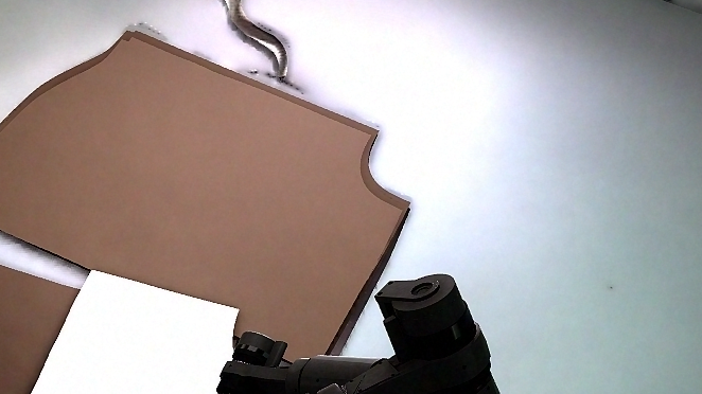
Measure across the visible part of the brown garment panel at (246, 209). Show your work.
Actual size: about 54.2 cm
Edge pixels: (23, 109), (373, 267)
Size in the image = sqrt((373 - 23)^2 + (267 - 109)^2) = 384 px
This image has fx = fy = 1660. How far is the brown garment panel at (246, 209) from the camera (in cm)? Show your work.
Depth = focal length * actual size / size in the image = 1660 * 54.2 / 384 = 234.3 cm
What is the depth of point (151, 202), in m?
2.253
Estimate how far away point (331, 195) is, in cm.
228.7
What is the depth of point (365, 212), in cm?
227.5
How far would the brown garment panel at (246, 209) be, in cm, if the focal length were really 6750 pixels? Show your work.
Depth = focal length * actual size / size in the image = 6750 * 54.2 / 384 = 952.7 cm
